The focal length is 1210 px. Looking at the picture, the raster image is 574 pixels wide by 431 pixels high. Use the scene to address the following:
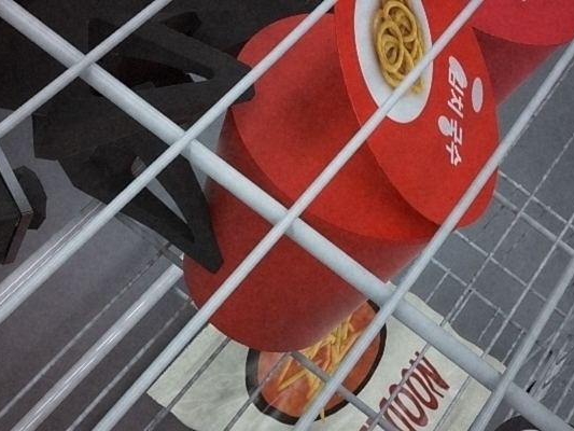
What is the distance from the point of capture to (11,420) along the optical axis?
0.812 metres

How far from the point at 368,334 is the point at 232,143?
246mm

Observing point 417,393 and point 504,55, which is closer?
point 504,55

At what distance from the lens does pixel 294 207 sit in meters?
0.217

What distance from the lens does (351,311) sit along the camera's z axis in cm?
50.4

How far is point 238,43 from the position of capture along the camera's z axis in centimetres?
49.9

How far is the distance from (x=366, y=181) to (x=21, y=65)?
0.448 feet

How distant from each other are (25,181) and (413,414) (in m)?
0.523

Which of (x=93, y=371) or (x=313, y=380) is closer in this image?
(x=313, y=380)

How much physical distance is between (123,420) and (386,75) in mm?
493

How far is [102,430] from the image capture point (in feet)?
0.589

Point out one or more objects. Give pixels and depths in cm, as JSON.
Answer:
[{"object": "white wire rack", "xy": [1, 302], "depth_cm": 48.1}]

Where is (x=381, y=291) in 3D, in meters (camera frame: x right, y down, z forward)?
(0.017, 0.013, 0.215)

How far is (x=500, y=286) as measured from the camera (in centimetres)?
102.4

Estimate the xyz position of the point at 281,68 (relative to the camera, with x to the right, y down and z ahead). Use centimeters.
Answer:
(-0.2, -5.5, 45.5)

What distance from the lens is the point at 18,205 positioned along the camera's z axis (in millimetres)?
314

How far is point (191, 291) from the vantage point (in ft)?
1.708

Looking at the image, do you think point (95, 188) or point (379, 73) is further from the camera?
point (95, 188)
